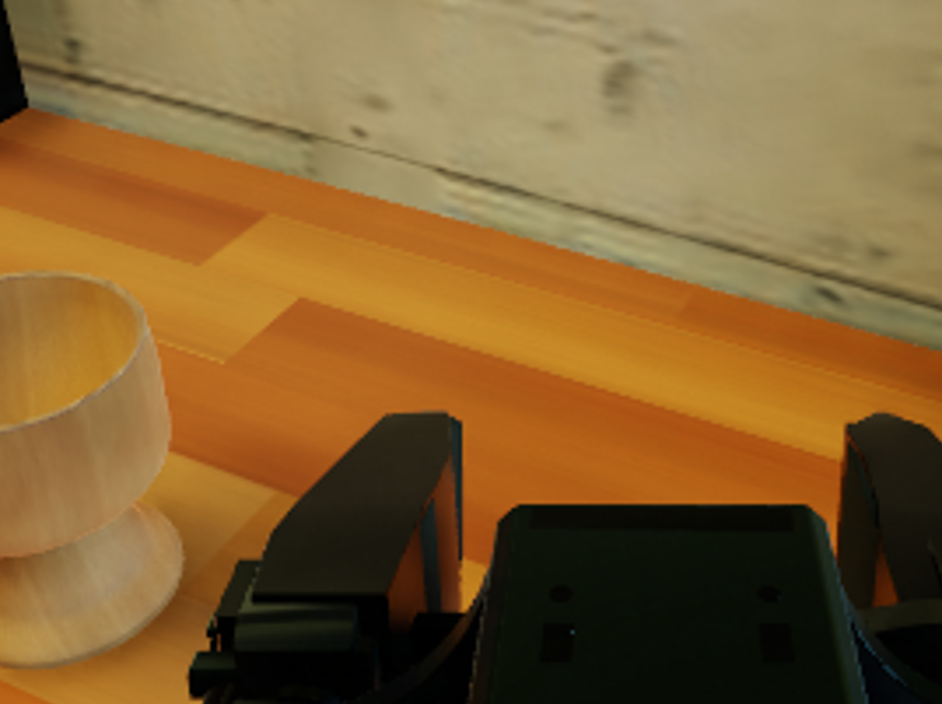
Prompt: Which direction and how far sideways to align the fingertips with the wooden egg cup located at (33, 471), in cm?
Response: Left: 9.7 cm

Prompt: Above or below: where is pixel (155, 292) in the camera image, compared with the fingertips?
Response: Above

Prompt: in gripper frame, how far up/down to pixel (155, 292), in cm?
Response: Down: 4.3 cm

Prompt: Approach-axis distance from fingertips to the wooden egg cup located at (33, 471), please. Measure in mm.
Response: Around 17 mm

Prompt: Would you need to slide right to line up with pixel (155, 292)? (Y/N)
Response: N

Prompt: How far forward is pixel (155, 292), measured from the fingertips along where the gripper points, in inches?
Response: Around 5.5 in

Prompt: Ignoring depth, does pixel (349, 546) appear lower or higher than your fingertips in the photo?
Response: Lower

